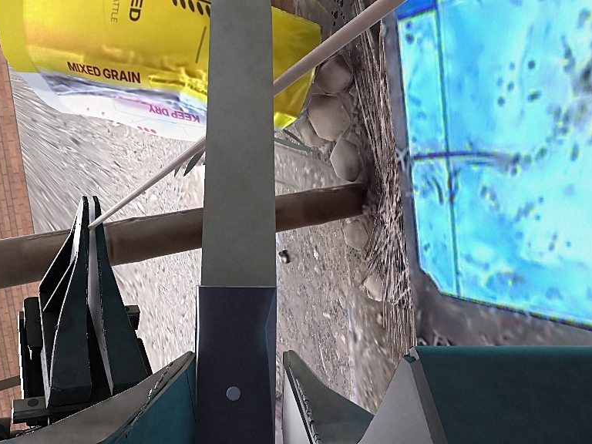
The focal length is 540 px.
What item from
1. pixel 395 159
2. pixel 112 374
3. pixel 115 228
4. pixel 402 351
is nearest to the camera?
pixel 112 374

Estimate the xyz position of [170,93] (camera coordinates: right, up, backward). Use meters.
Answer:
(-0.241, 0.247, -1.022)

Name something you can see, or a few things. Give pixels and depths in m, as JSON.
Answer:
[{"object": "grey round stone", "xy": [331, 79], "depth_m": 1.111}, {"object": "long thin stick", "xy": [318, 53], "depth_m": 0.122}, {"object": "knife", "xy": [237, 190], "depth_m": 0.135}, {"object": "loose angular stone", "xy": [353, 228], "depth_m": 1.143}]

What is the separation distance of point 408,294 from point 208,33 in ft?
2.083

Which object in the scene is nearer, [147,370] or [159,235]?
[147,370]

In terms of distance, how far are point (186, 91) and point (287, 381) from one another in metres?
0.985

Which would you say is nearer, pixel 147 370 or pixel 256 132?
pixel 256 132

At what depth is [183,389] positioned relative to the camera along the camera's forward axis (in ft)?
0.368

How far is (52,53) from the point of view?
0.907 m

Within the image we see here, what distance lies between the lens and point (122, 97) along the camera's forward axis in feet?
3.327

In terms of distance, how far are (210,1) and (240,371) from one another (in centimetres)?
104.5

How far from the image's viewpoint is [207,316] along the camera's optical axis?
0.420 ft

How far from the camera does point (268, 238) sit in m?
0.135

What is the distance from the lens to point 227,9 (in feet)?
0.452

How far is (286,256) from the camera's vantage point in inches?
64.10

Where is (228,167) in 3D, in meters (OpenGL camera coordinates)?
(-0.017, 0.014, -0.135)

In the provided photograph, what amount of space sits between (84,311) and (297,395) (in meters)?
0.257

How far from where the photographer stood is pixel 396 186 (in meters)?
1.007
